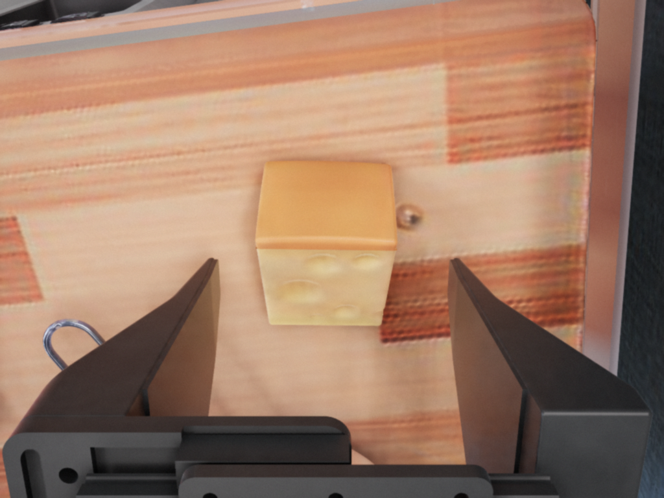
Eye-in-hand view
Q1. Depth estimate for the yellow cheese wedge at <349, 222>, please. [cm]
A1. ~19.4 cm

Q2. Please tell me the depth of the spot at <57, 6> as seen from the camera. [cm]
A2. ~47.9 cm

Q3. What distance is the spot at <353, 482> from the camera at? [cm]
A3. ~11.4 cm

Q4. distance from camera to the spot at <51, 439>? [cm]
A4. ~12.5 cm

